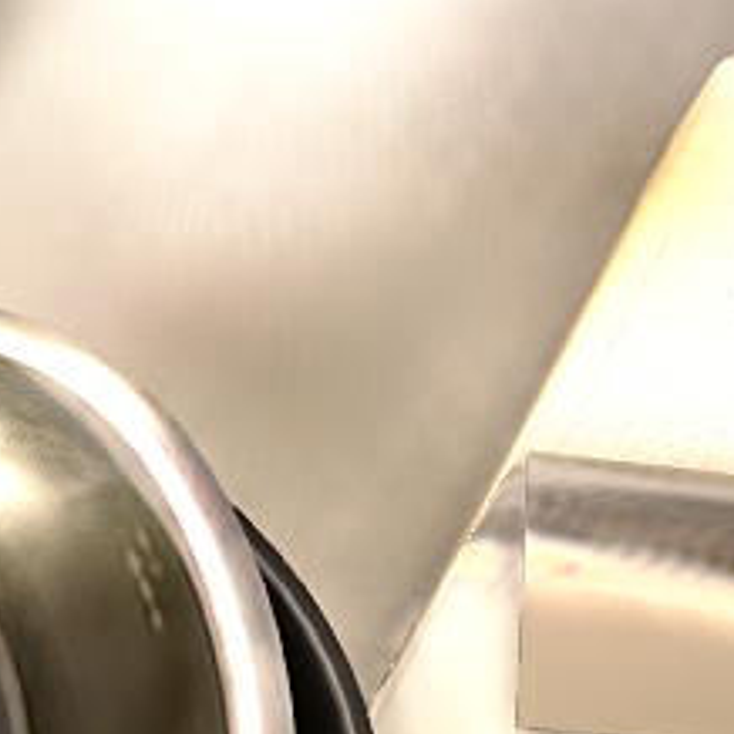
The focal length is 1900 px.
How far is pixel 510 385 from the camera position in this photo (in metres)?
0.602

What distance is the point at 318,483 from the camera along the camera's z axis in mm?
570

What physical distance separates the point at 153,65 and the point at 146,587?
246mm

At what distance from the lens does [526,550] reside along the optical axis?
510 mm

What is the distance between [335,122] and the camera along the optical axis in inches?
24.97

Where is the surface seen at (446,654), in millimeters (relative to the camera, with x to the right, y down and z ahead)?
(21, 75, 496)

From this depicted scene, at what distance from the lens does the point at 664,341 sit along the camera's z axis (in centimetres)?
55.9

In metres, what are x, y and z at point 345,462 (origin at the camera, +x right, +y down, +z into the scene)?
(-0.007, 0.029, 0.575)

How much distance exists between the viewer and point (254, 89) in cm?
63.3

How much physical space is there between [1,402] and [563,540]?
16.0cm

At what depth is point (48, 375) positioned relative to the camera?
439 mm

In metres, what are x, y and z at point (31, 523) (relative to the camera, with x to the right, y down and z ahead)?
(-0.080, 0.037, 0.447)

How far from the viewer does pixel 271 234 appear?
0.608 m

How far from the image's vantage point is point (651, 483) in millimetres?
529
